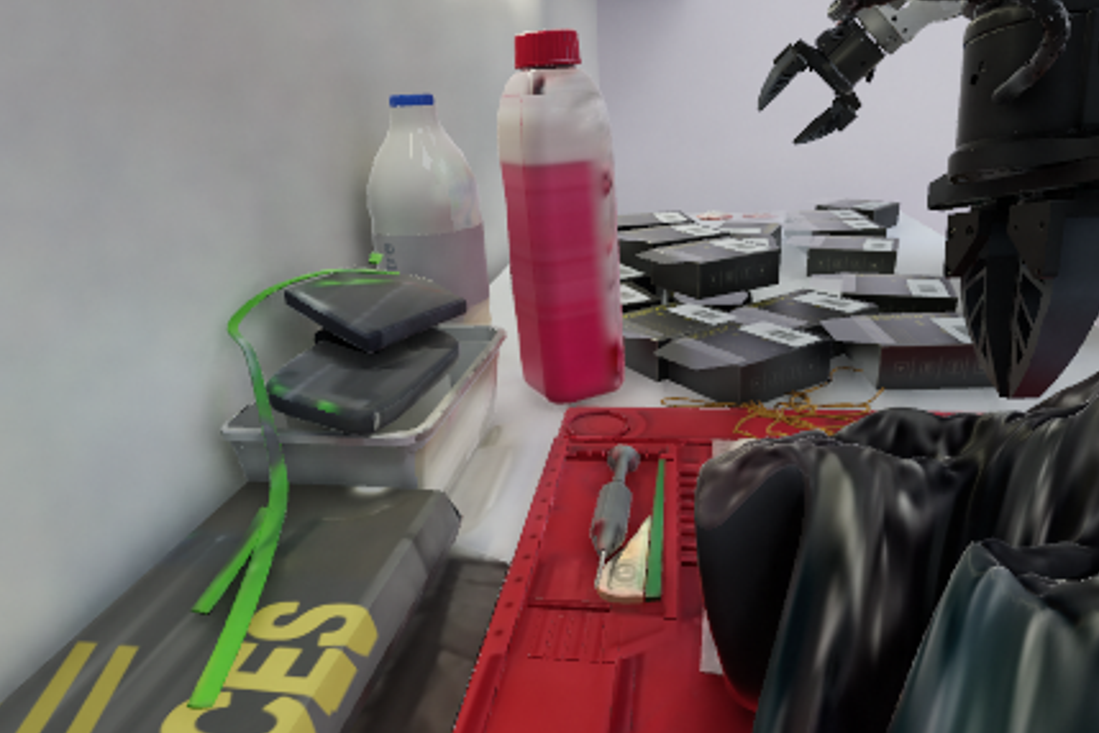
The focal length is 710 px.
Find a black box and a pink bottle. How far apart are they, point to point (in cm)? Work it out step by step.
Black box: pixel (892, 339), depth ≈ 49.7 cm
Pink bottle: pixel (585, 324), depth ≈ 48.7 cm
Difference across the image ≈ 21.4 cm
Depth difference = 49.7 - 48.7 = 1.0 cm
Straight-line distance = sqrt(difference across the image^2 + depth difference^2) = sqrt(21.4^2 + 1.0^2) = 21.4 cm
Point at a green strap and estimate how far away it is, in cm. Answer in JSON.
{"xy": [226, 649], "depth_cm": 24.7}
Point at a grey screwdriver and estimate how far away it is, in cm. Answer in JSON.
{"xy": [605, 518], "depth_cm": 33.3}
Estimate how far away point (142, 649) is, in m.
0.25
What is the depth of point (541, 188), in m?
0.44
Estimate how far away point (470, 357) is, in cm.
48.4
